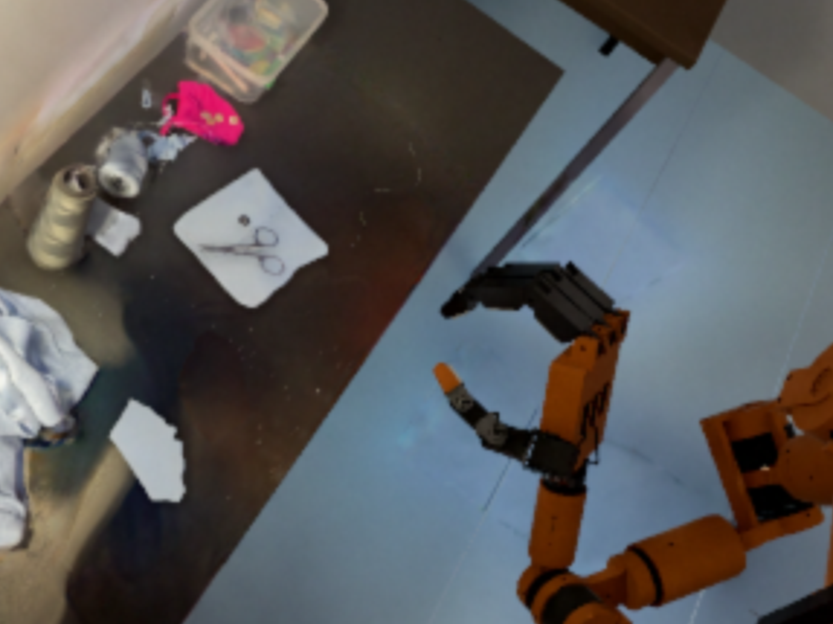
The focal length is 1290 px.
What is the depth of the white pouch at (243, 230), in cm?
138.2
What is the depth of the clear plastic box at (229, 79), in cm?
145.1
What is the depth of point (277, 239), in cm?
136.7
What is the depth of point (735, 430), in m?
1.45
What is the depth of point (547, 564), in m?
1.38
